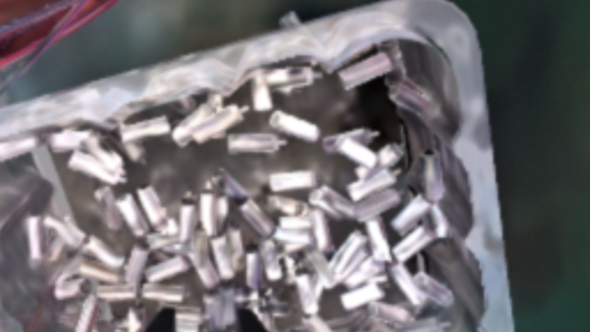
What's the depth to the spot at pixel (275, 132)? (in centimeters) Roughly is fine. 16
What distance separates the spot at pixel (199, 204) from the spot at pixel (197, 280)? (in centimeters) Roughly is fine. 3
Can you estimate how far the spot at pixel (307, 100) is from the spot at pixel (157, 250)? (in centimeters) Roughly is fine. 7
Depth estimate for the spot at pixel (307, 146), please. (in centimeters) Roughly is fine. 16
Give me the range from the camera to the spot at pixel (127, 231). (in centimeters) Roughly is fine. 17
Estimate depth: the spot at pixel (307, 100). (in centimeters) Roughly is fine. 16
